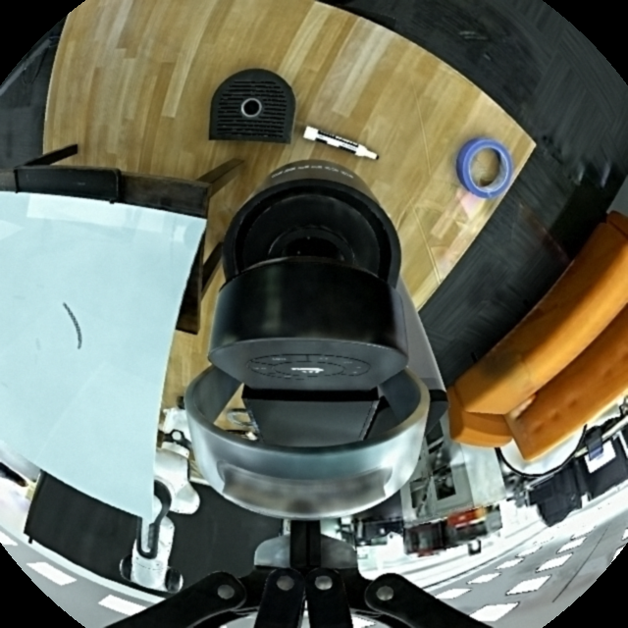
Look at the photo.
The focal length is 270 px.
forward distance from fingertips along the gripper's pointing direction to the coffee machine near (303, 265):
0.042 meters
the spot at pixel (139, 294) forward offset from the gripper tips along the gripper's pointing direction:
0.125 meters
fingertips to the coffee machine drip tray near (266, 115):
left by 0.062 meters; up by 0.262 meters; forward by 0.298 meters
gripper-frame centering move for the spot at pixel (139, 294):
left by 0.147 meters; up by 0.056 meters
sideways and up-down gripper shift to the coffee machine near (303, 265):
left by 0.001 meters; up by 0.090 meters
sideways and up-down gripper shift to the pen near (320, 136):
right by 0.012 meters; up by 0.234 meters
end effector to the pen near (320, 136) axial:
0.321 meters
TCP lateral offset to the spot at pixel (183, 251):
left by 0.110 meters
